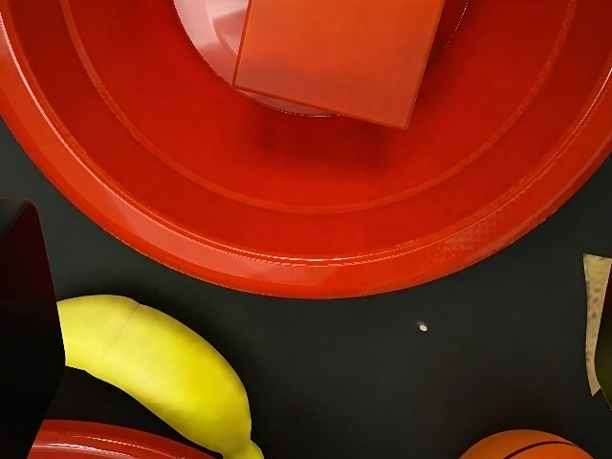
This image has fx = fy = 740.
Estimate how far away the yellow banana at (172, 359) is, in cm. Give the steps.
True span ≈ 2.9 cm
Edge pixels: (144, 406), (191, 329)
Span in pixels = √((191 - 144)² + (406 - 329)²) = 90 px
Depth = focal length × true span / span in pixels = 740 × 2.9 / 90 = 23.8 cm
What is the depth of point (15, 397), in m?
0.065
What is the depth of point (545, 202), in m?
0.189
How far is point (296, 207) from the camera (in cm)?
21.0
